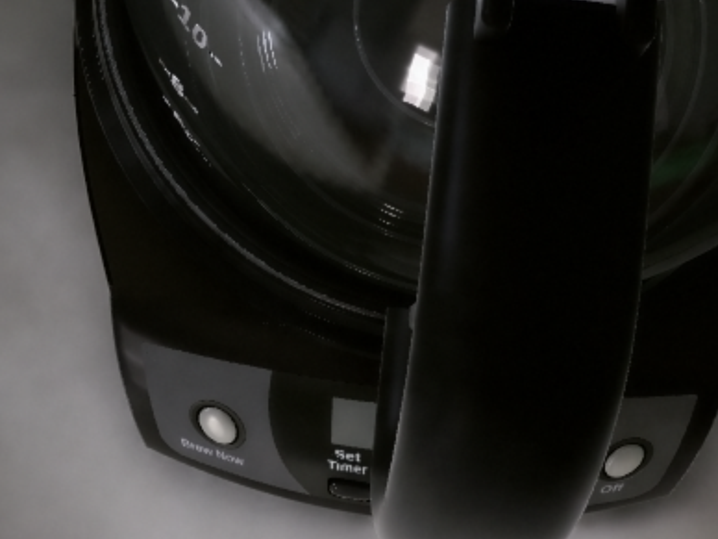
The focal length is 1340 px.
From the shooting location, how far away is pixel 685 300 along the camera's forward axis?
31.2 centimetres

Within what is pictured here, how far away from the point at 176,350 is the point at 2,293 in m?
0.068

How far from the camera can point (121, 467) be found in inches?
13.56

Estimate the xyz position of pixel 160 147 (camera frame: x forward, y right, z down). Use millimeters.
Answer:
(303, -45, -28)

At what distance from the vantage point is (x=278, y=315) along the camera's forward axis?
305mm

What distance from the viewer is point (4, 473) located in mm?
344

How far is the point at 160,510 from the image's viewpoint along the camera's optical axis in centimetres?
34.3

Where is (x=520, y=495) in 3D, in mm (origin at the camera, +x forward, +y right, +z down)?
(181, 22, 31)

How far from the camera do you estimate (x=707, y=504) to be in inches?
13.48

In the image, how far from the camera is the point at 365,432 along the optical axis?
316 millimetres

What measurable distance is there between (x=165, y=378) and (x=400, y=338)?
67 millimetres

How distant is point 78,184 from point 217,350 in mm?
76

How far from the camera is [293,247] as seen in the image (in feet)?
1.009

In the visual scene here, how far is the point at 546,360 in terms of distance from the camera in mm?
169

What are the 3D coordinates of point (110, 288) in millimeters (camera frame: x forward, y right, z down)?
(312, -58, 4)

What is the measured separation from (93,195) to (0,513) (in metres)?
0.091
